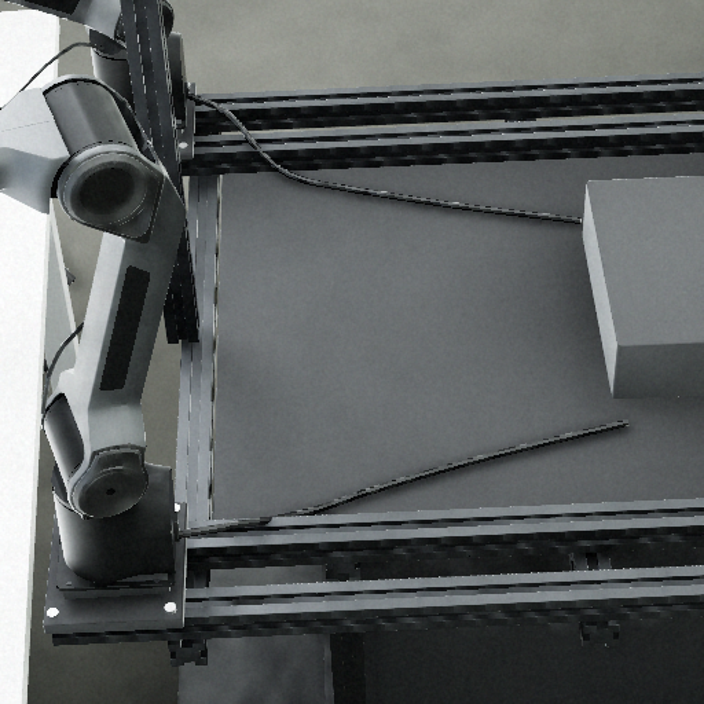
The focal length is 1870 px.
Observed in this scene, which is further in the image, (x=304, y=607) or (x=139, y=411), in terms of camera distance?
(x=304, y=607)

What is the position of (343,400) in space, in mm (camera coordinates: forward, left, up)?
(1705, 8, -45)

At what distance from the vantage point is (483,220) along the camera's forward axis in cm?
187.8

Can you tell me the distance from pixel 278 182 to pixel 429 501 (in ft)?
1.509

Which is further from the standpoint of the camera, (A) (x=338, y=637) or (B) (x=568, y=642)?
(B) (x=568, y=642)

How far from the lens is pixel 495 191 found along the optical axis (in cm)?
190.9

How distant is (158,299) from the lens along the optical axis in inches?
52.49

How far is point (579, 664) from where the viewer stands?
1.833 metres

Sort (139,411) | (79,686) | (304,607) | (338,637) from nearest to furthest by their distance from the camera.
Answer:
(139,411) → (304,607) → (338,637) → (79,686)

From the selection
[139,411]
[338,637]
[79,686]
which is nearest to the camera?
[139,411]

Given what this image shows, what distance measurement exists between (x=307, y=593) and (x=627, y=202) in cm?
52.3

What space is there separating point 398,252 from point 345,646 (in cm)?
40.3

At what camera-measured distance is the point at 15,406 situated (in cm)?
170.4

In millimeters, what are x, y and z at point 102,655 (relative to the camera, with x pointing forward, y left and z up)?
(2412, 322, -391)

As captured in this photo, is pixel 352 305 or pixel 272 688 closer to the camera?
pixel 352 305

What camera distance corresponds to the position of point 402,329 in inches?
69.68

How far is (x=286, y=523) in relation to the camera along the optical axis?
5.160 feet

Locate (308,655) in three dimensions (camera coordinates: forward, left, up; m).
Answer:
(2.176, 0.050, -0.353)

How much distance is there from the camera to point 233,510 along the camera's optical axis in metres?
1.616

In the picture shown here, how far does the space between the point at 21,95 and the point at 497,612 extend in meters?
0.584

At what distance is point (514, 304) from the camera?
1.789m

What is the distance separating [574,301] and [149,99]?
0.468 metres

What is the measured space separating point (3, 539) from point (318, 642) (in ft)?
2.211
